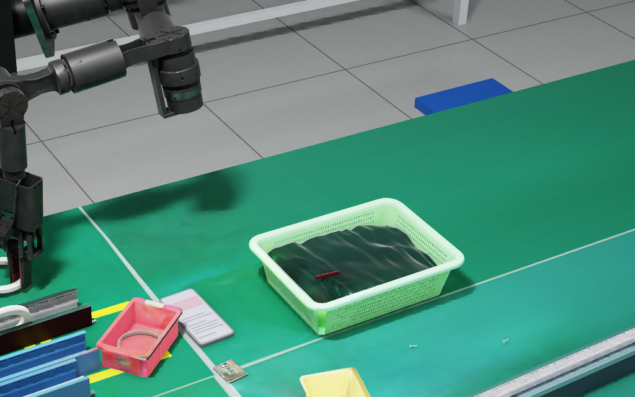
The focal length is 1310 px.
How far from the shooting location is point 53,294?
2318 mm

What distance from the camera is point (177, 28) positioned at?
234.5 centimetres

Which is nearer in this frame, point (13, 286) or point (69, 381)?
point (69, 381)

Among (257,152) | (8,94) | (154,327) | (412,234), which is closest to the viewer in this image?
(8,94)

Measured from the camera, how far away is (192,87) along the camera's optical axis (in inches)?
92.70

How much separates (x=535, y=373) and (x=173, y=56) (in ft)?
2.763

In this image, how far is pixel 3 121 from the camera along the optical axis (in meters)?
2.200

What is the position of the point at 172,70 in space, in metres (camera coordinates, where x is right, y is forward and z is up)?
(-0.259, 2.329, 0.228)

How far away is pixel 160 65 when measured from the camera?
2336 millimetres

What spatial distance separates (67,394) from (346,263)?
22.51 inches

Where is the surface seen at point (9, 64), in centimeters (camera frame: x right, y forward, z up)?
(-60.6, 257.1, 26.4)

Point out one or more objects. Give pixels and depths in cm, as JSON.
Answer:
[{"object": "red plastic basket", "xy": [146, 350], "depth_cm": 226.7}, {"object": "blue rail", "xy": [87, 359], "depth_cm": 219.4}, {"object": "white tape roll", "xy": [8, 311], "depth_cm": 219.0}, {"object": "small square plate", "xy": [227, 368], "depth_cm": 223.5}, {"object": "green plastic basket", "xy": [304, 307], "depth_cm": 232.6}]

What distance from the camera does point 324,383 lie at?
216.2cm

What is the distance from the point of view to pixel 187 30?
2330mm

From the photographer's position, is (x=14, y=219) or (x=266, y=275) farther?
(x=266, y=275)

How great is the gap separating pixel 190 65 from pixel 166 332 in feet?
1.572

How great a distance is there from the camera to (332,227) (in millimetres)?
2505

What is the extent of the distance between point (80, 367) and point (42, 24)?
0.746 m
